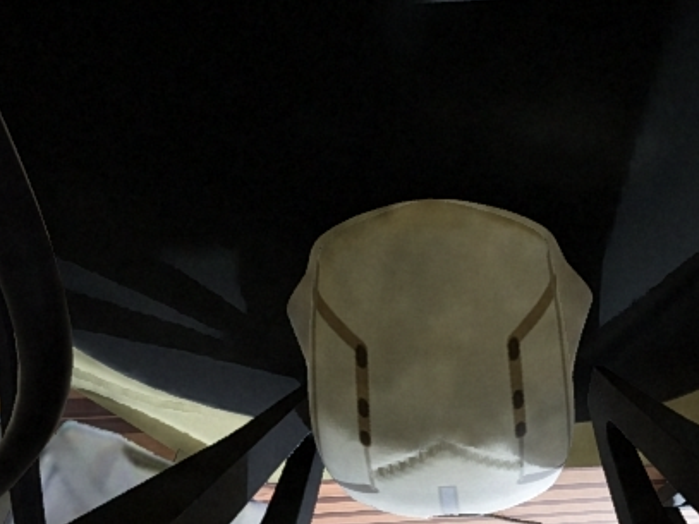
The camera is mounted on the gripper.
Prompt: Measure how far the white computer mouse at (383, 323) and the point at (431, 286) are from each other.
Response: 10 mm

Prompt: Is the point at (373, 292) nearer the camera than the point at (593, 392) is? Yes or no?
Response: yes

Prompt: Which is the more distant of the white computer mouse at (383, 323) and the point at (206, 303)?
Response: the point at (206, 303)

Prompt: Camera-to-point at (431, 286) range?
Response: 62 mm

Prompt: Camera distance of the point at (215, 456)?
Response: 78 mm

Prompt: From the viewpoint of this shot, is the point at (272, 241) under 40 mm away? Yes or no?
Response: no

